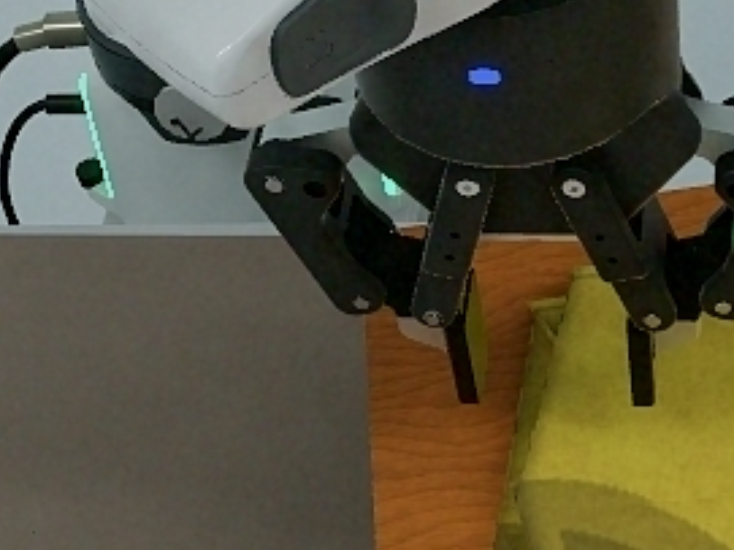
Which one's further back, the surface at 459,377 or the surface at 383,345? surface at 383,345
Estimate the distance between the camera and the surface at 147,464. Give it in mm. 702
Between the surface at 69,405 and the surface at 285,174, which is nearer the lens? surface at 285,174
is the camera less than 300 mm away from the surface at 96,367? nope
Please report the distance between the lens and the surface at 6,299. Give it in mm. 774
